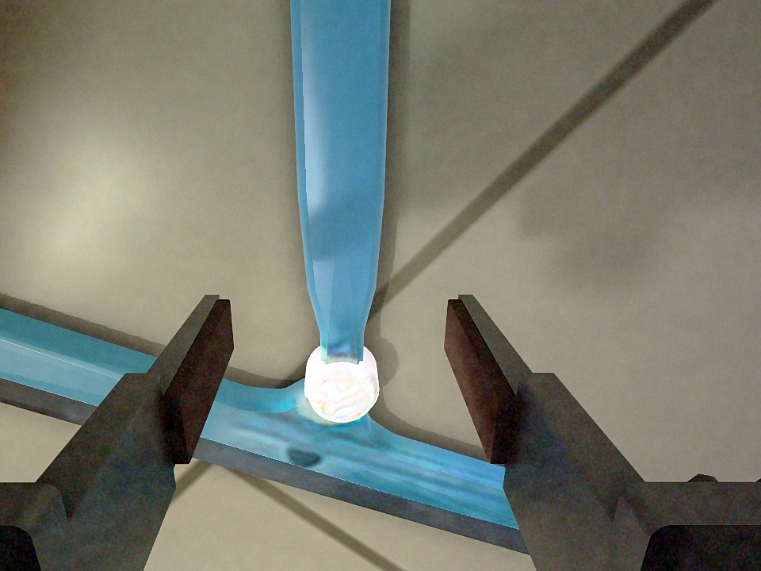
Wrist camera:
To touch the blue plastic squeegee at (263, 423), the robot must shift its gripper 2.9 cm to the left, 6.4 cm down and 4.3 cm forward.
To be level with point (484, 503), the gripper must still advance 4.5 cm.
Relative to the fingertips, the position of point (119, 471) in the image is lower.
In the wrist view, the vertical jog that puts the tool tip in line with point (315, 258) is 0.5 cm up.
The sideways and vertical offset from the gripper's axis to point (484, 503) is 6.2 cm to the right and 10.7 cm down.
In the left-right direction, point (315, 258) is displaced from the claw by 0.8 cm to the left.
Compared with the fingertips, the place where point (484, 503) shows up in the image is lower.
